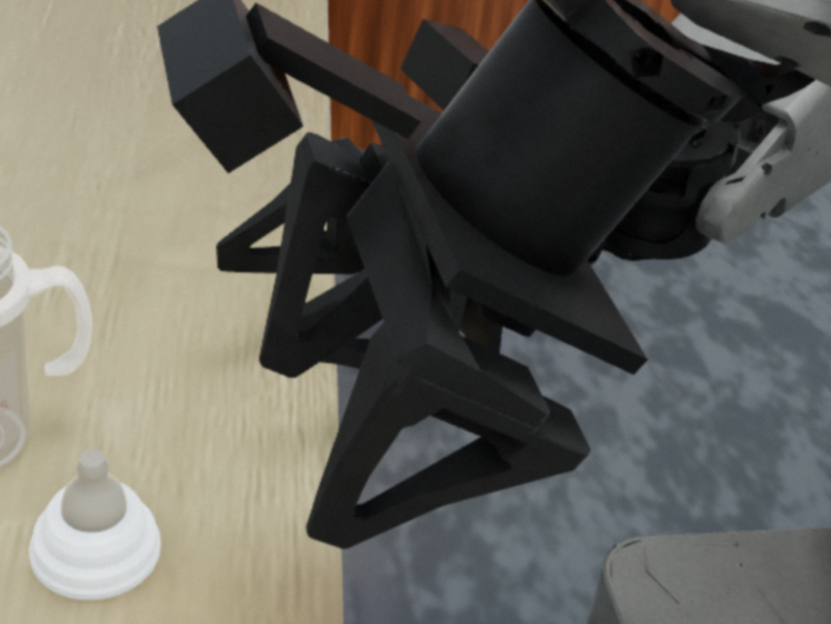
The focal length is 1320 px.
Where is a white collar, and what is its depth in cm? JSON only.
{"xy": [52, 542], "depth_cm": 50.8}
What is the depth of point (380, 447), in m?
0.345
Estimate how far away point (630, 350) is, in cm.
34.4
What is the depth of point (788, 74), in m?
0.351
